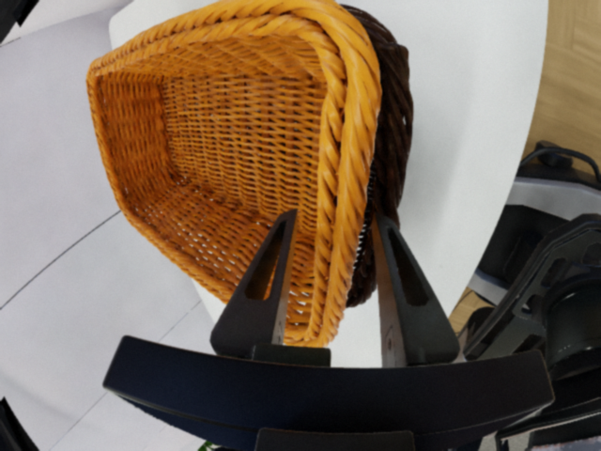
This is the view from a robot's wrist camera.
- Which has more distance from the camera: pixel column 59, row 333 or the orange brown basket at column 302, row 35?
A: the orange brown basket at column 302, row 35 B: pixel column 59, row 333
- B
- Judging by depth only, is pixel column 471, row 200 nearer to the viewer than pixel column 10, row 163?
A: Yes B: No
- A
- Distance of pixel column 19, row 85 from the lens?
A: 0.16 metres B: 0.24 metres C: 0.35 metres
- B
- Report the point-to-point distance between pixel column 228, row 286 and the orange brown basket at column 302, row 35.
A: 0.18 metres B: 0.10 metres C: 0.33 metres D: 0.06 metres
- A
